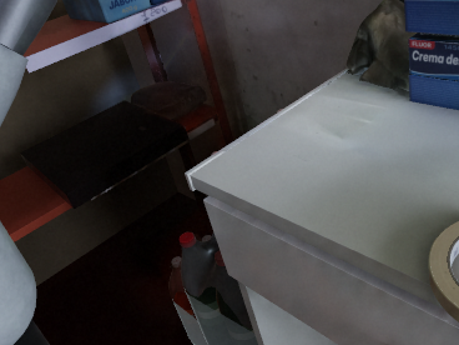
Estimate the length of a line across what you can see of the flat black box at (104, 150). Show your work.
True size ≈ 35.3 cm
Edges: (45, 182), (166, 118)
Size in the image = √((166 - 45)² + (182 - 118)²) = 137 px
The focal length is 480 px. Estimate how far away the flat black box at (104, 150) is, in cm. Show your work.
Distance from the camera = focal length × true size / size in the image = 480 × 35.3 / 137 = 123.7 cm
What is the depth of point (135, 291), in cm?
171.1
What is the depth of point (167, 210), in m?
2.102
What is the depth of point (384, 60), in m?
0.579
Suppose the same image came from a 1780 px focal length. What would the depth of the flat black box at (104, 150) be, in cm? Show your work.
Distance from the camera = focal length × true size / size in the image = 1780 × 35.3 / 137 = 458.6 cm
